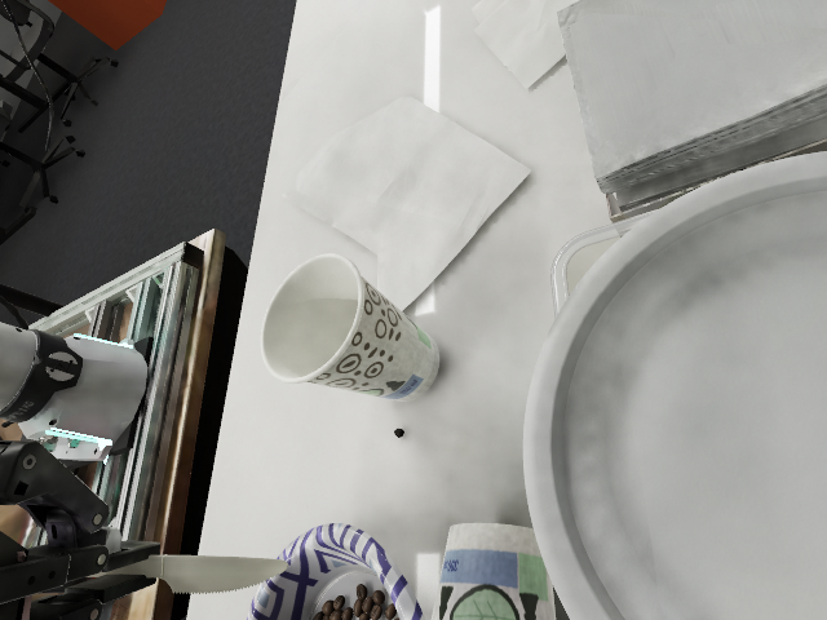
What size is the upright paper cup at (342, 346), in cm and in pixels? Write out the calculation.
Physical size ≈ 12.3 cm
Edges: (279, 286), (398, 401)
Size in pixels = √((398 - 279)² + (401 - 286)²) = 165 px
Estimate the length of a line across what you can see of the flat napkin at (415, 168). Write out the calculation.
Physical size ≈ 14.6 cm
Edges: (354, 238), (456, 124)
Size in pixels = √((456 - 354)² + (238 - 124)²) = 153 px
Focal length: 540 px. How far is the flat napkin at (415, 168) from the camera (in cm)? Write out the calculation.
Distance = focal length · physical size / size in pixels = 540 · 14.6 / 153 = 51.5 cm
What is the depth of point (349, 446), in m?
0.444
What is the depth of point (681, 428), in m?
0.221
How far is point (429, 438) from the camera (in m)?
0.407
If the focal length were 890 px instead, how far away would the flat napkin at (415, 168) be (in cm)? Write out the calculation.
Distance = focal length · physical size / size in pixels = 890 · 14.6 / 153 = 84.9 cm
